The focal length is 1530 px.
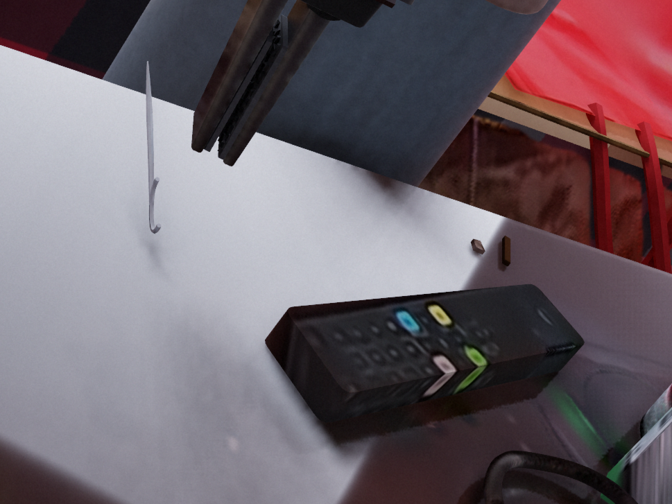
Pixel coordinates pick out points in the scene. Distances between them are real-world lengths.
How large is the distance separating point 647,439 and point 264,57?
221 millimetres

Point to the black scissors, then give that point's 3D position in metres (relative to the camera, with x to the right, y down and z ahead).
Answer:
(623, 498), at (0.113, 0.097, 0.606)

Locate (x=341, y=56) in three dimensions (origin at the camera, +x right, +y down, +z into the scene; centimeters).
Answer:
(0.3, -9.3, 73.1)

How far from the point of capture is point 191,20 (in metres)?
0.76

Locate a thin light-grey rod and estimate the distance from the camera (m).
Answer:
(150,156), 0.578 m

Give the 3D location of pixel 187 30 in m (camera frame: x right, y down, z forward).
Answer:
(-0.074, -0.110, 0.763)

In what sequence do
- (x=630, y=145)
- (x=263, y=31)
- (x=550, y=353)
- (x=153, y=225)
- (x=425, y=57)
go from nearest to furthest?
(x=263, y=31) < (x=153, y=225) < (x=550, y=353) < (x=425, y=57) < (x=630, y=145)

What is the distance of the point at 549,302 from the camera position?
682mm

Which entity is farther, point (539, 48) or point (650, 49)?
point (650, 49)

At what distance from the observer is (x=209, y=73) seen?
756 mm

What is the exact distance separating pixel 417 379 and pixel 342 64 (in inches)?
8.44

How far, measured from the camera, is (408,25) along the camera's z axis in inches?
28.43

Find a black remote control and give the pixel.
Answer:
(334, 374)

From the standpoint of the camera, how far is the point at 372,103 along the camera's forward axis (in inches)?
29.37

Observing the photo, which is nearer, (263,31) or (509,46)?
(263,31)

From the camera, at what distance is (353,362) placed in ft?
1.82

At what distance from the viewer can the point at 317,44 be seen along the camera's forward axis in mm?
730

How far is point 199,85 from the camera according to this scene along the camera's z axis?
2.494ft

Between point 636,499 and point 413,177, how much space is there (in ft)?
0.82

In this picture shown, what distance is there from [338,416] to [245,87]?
0.398 ft
